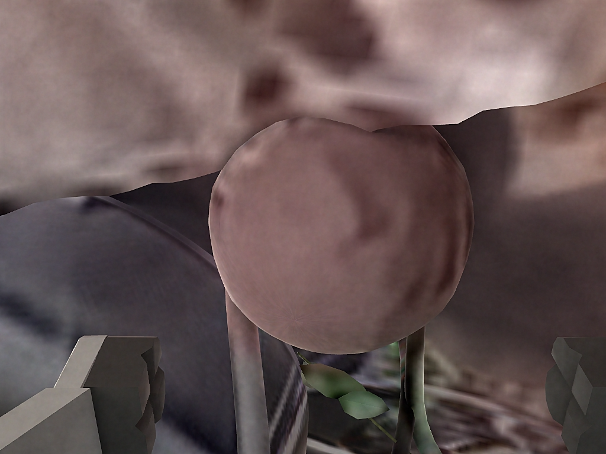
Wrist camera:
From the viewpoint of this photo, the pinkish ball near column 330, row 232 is 0.142 meters away.
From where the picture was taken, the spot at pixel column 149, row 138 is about 0.151 meters away.
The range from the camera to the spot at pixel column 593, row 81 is 0.126 meters.
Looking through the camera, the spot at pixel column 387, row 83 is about 0.139 meters away.
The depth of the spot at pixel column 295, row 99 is 0.154 meters.
